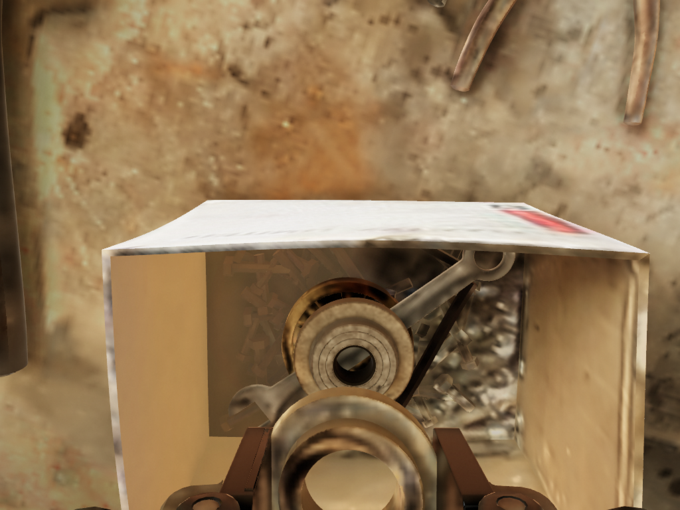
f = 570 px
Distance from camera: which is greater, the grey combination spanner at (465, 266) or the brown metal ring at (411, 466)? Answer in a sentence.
Of the grey combination spanner at (465, 266) and the brown metal ring at (411, 466), the one farther from the camera is the grey combination spanner.

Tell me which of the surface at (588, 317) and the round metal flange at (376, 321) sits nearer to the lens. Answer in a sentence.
Of the surface at (588, 317) and the round metal flange at (376, 321), nearest the camera position is the surface at (588, 317).

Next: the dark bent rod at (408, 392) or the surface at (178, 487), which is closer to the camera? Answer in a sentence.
Measured from the camera, the closer of the dark bent rod at (408, 392) and the surface at (178, 487) is the surface at (178, 487).

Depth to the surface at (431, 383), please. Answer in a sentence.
The surface at (431, 383) has a depth from the camera of 30.8 centimeters.

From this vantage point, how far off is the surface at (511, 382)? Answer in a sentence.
By my estimate, the surface at (511, 382) is 30.7 centimeters from the camera.

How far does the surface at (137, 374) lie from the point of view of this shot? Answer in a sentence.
By my estimate, the surface at (137, 374) is 20.8 centimeters from the camera.

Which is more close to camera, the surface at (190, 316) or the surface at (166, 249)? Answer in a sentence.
Of the surface at (190, 316) and the surface at (166, 249), the lower depth value goes to the surface at (166, 249).

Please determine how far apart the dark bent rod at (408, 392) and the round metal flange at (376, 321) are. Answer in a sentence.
distance from the dark bent rod at (408, 392) to the round metal flange at (376, 321) is roughly 5.1 centimeters

